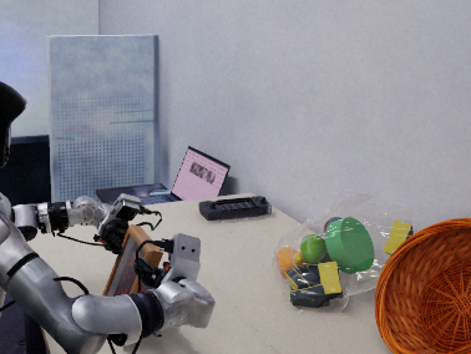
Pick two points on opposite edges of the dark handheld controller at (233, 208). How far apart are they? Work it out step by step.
Physical span ≈ 22.6 cm
Endpoints: (199, 212), (271, 204)
Span in the image = √((271 - 199)² + (212 - 204)²) = 72 px
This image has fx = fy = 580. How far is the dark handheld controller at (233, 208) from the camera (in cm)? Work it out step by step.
Depth = focal length · physical span / span in the image = 580 · 22.6 / 72 = 182.1 cm
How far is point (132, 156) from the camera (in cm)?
297.4
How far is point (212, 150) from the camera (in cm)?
236.9
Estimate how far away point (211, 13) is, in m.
2.303
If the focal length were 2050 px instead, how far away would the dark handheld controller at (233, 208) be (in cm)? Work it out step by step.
Depth = focal length · physical span / span in the image = 2050 · 22.6 / 72 = 643.5 cm
